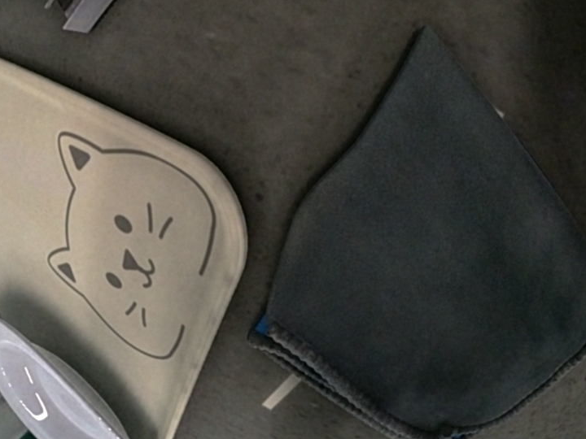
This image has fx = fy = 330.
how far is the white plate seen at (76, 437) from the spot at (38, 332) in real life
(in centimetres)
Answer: 14.0 cm
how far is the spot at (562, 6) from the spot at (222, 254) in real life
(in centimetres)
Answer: 16.7 cm
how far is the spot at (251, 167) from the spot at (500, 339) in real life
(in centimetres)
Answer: 11.8 cm
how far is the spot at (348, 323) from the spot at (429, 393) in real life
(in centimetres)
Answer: 5.0 cm
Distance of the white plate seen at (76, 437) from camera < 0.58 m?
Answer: yes
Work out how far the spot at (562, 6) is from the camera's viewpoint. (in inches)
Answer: 2.9 in
